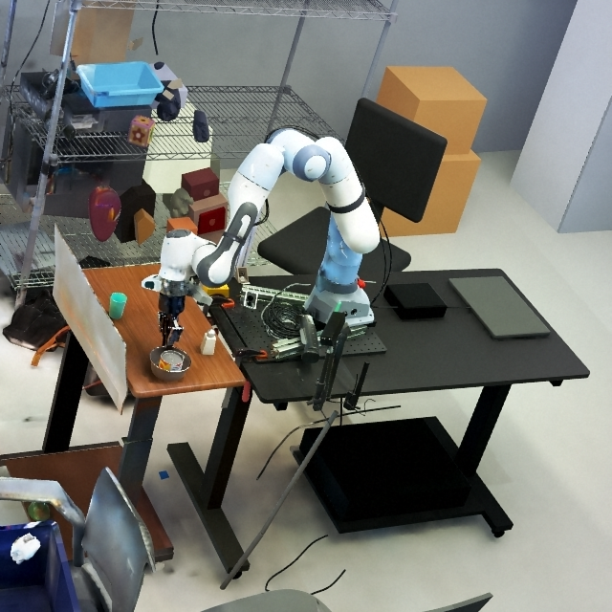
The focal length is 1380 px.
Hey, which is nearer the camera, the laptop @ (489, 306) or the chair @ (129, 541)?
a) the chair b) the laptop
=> a
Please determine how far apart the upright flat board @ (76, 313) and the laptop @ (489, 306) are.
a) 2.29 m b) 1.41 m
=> b
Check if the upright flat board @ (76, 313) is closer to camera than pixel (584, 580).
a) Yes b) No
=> a
